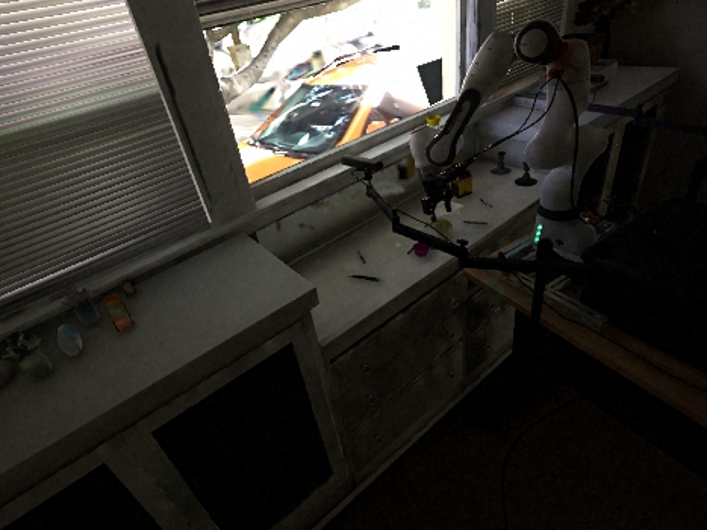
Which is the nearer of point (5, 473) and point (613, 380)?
point (5, 473)

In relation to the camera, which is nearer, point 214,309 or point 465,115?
point 214,309

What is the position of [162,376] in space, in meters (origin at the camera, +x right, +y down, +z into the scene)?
(-0.440, 0.254, 0.952)

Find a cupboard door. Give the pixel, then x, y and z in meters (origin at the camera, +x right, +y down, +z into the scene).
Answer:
[212,468], at (-0.410, 0.586, 1.210)

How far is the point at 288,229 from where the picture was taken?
1569 millimetres

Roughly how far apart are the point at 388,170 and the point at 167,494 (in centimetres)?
138.0

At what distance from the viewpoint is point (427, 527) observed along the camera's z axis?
1.622 metres

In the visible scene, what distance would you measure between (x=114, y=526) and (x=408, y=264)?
3.764 ft

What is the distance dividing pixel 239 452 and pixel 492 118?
5.864 ft

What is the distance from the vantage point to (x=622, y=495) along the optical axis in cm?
163.1

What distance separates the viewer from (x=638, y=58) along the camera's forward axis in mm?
2382

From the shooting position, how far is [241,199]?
1.383m

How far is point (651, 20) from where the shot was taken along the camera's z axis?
225.7 cm

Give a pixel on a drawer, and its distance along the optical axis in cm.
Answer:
(418, 353), 164.3 cm

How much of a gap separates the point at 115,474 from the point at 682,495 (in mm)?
1902

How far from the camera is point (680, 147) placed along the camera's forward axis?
2439 mm

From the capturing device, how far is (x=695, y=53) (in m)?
2.192

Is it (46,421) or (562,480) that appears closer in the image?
(46,421)

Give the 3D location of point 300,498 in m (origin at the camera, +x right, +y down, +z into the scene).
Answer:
(-0.201, 0.861, 1.564)
